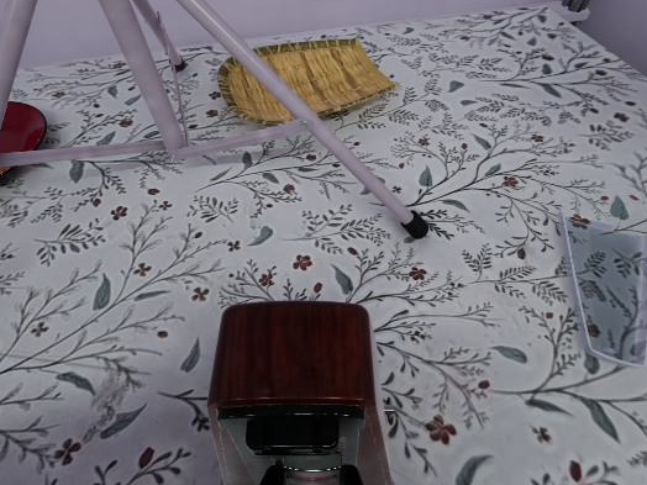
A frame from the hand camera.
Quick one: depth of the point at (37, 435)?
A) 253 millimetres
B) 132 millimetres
A)

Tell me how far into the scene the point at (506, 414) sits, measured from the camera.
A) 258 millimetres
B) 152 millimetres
A)

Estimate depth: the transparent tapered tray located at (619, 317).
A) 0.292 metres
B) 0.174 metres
A)

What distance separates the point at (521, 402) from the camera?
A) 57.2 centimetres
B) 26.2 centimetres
B)

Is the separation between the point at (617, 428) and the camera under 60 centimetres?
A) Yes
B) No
A)

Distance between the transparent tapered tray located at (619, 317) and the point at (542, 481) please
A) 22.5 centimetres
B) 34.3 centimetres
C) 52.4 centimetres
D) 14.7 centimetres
D)

